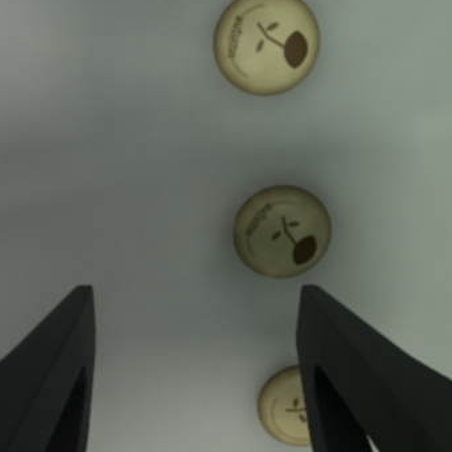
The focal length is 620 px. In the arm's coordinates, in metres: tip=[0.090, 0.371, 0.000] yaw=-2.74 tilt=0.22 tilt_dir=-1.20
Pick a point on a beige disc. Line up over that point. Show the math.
Beige disc: pixel (267, 40)
Spot straight below the gripper: (188, 231)
Offset right in the picture ~ 0.018 m
Offset up in the picture ~ 0.049 m
Picture right, in the arm's axes = (cos(yaw), sin(yaw)) = (cos(-2.74), sin(-2.74)) = (-0.920, -0.391)
Picture up, in the arm's axes = (-sin(yaw), cos(yaw)) = (0.391, -0.920)
Move = offset right * picture right + offset up * picture up = 0.018 * (-0.920, -0.391) + 0.049 * (0.391, -0.920) = (0.003, -0.052) m
Goal = tip + move = (0.090, 0.371) + (0.003, -0.052) = (0.093, 0.319) m
Distance to move = sqrt(0.003**2 + (-0.052)**2) = 0.052 m
Lined up before the move (within 0.02 m)? 0.052 >= 0.02, so no
